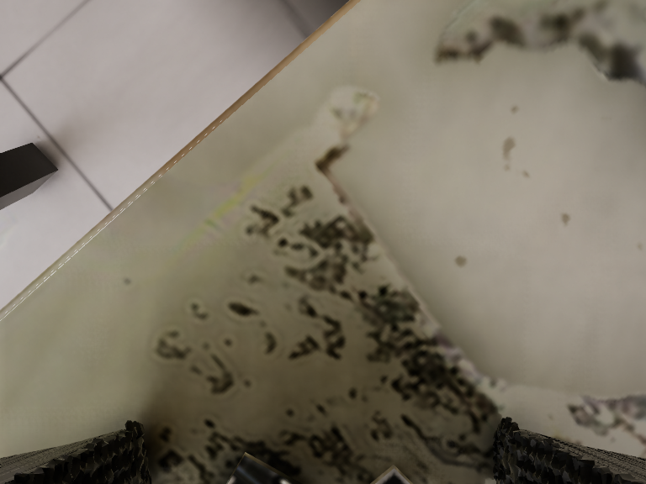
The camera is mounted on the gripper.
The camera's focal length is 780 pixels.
(1) So how far away from us is the spot at pixel (391,424) in this picture, in cm?
Solution: Somewhere near 19 cm.
(2) In three-dimensional space, how far apart are the spot at pixel (420,106) and the spot at pixel (508,366), in cm?
Solution: Around 7 cm, point to point.
(3) Looking at this photo, what's the depth of the spot at pixel (508,366), in cm?
Solution: The spot at pixel (508,366) sits about 19 cm away.
(4) Tell me how far into the scene the spot at pixel (516,106) sits, measured from the camera. I need it in cm.
Solution: Its depth is about 17 cm.
